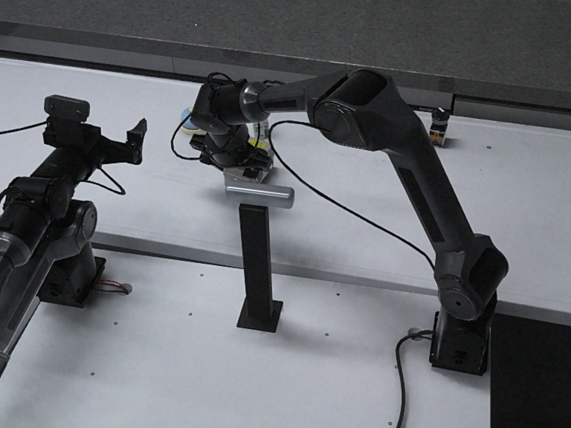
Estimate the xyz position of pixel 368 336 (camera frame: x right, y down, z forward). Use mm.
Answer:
(122, 181, 1099)

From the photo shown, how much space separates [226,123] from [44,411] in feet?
1.544

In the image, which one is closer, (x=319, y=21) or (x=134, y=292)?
(x=134, y=292)

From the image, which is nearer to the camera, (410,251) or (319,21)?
(410,251)

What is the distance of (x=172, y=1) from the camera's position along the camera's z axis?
162.9 cm

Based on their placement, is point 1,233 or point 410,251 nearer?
point 1,233

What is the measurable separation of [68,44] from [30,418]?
887 mm

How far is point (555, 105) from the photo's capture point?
1391mm

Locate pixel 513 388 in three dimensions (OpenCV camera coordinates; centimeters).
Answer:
(58.4, 44.7, 191.1)

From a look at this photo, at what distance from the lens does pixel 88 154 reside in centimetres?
107.2

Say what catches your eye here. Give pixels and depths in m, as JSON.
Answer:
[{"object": "black rotary knob switch", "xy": [439, 131], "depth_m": 1.375}]

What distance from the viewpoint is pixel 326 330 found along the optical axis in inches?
43.66

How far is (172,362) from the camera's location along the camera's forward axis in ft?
3.514

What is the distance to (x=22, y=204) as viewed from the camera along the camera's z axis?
964 mm

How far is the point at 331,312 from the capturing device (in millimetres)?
1133

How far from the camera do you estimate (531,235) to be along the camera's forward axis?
4.032 ft

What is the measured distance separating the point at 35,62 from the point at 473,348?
1.165 m

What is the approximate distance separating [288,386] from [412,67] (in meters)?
0.691
